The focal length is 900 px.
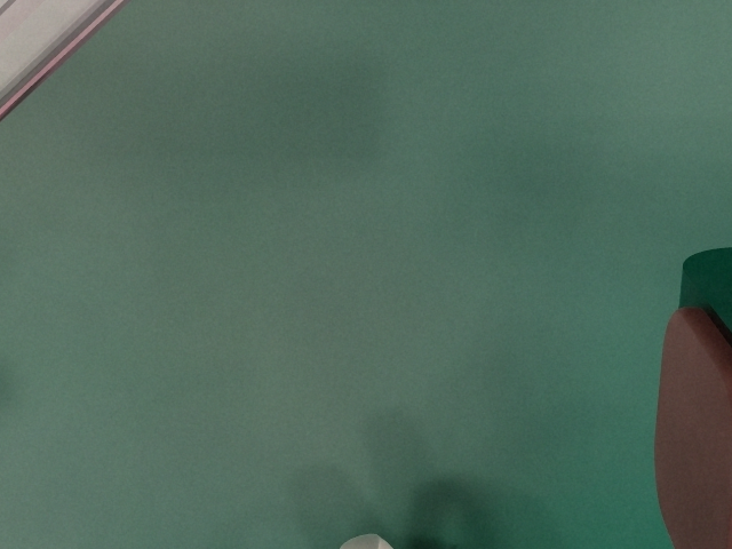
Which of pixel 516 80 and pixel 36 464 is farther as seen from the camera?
pixel 36 464

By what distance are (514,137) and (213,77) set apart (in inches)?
4.08

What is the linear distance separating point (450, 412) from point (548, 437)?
0.126 ft

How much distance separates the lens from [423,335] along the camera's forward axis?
0.329m

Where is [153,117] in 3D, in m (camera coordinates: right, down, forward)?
(-0.073, -0.054, 0.310)

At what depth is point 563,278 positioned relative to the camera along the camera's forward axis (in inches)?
12.56

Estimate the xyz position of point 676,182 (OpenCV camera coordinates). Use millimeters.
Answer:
(105, -31, 306)

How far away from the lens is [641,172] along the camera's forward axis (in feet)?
1.003

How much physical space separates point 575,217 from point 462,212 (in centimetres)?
3.9

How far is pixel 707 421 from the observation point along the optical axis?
0.097m

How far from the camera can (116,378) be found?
34.2 centimetres

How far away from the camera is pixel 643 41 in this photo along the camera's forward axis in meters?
0.293

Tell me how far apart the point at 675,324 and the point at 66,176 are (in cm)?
25.6

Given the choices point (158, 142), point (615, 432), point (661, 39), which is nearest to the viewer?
point (661, 39)

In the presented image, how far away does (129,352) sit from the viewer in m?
0.338

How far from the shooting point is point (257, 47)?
0.300 m

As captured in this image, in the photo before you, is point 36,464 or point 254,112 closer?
point 254,112

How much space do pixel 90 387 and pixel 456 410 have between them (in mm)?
139

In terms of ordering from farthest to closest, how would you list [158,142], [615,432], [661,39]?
[615,432] > [158,142] > [661,39]

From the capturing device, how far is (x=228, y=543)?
0.362m

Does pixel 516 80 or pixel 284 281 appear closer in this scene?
pixel 516 80

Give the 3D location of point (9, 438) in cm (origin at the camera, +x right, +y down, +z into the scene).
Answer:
(-13.9, 6.4, 35.2)

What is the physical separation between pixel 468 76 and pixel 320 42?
5.0 centimetres
